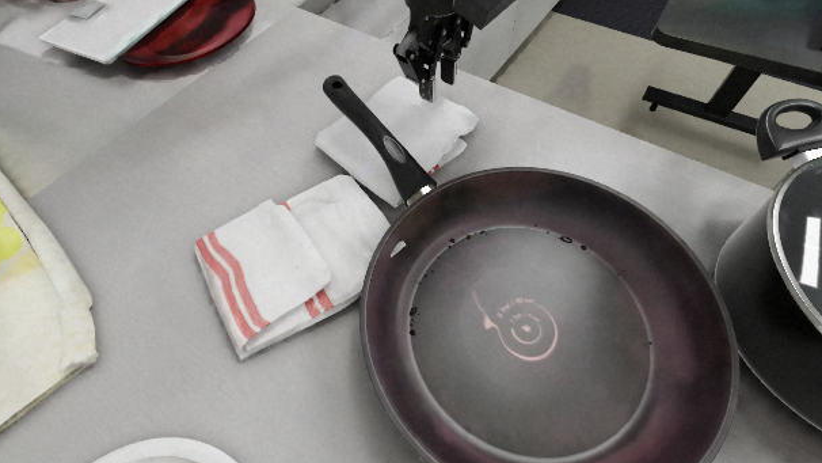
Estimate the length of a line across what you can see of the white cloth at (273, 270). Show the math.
Physical size ≈ 19.7 cm
Edge pixels: (214, 300), (383, 215)
Apparent size = √((383 - 214)² + (300 - 215)²) = 189 px
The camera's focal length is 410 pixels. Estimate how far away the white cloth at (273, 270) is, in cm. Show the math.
Distance from the camera = focal length · physical size / apparent size = 410 · 19.7 / 189 = 42.7 cm
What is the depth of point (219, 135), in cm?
58.6
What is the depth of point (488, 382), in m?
0.380
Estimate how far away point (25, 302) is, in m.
0.448
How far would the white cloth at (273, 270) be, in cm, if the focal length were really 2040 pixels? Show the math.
Distance from the camera = focal length · physical size / apparent size = 2040 · 19.7 / 189 = 212.6 cm
